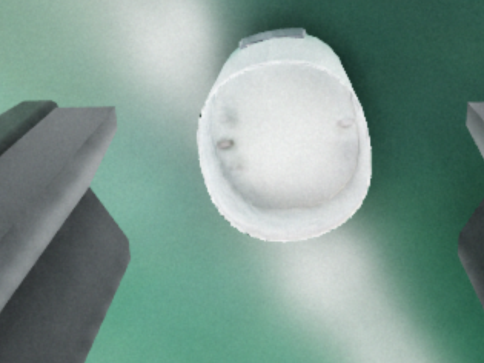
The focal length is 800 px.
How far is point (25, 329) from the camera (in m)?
0.076
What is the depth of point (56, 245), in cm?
9.0
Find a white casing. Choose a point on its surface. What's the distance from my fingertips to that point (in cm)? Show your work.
Where the fingertips would meet: pixel (293, 178), depth ≈ 11.0 cm
White casing: pixel (315, 149), depth ≈ 14.1 cm
Forward = object depth − fingertip depth = 14.1 − 11.0 = 3.1 cm
Right of the fingertips ≈ 0.3 cm
Down from the fingertips ≈ -0.7 cm
Distance = √(forward² + right² + down²) = √(3.1² + 0.3² + (-0.7)²) = 3.2 cm
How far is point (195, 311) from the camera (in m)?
0.178
